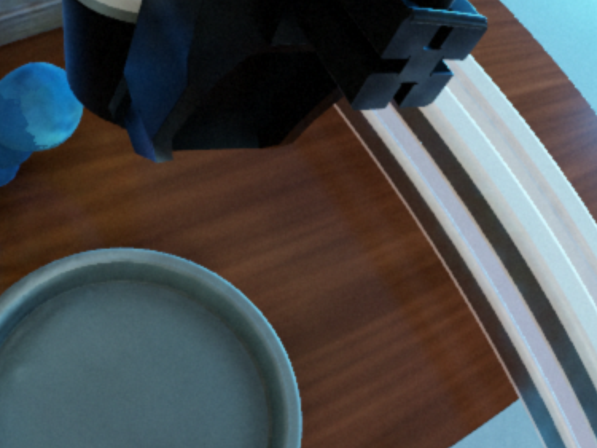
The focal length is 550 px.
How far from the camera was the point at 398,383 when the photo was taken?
164 millimetres

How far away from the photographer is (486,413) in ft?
0.548

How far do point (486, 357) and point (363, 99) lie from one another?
15.3 centimetres

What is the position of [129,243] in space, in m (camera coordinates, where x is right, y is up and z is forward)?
(-0.051, -0.005, 0.163)

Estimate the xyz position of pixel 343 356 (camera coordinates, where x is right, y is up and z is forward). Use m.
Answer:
(0.014, -0.039, 0.163)

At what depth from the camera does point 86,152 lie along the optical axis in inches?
6.87

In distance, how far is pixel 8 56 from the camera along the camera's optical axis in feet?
0.615

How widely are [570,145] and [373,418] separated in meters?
0.170

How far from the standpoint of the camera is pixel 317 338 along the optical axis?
164mm

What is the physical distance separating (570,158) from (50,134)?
0.725 feet

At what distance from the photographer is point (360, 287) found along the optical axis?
17.6 cm

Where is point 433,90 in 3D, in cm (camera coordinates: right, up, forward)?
(1.3, 1.2, 5.0)

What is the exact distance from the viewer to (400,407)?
0.526ft

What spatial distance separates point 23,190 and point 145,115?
0.382ft

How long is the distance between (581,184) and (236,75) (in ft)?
0.695

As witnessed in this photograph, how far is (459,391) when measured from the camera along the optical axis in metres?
0.168

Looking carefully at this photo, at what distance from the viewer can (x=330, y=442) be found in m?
0.149
